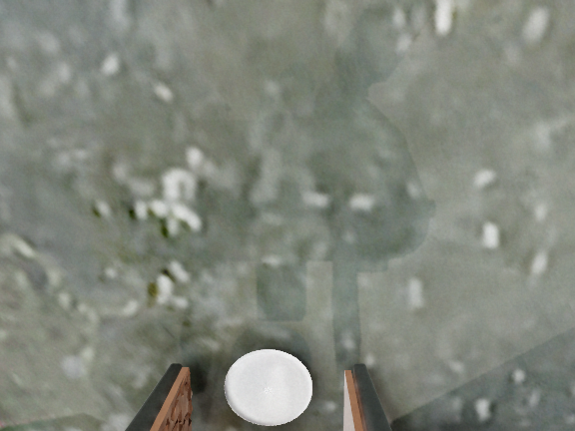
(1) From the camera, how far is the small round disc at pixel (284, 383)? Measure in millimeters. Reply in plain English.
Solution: I'd estimate 171 millimeters.
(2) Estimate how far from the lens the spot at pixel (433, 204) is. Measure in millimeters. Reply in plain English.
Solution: Estimated at 160 millimeters.
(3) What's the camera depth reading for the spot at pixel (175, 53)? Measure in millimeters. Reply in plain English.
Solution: Looks like 148 millimeters.
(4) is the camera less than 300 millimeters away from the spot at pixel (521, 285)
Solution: yes
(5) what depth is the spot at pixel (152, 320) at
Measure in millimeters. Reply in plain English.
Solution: About 175 millimeters.
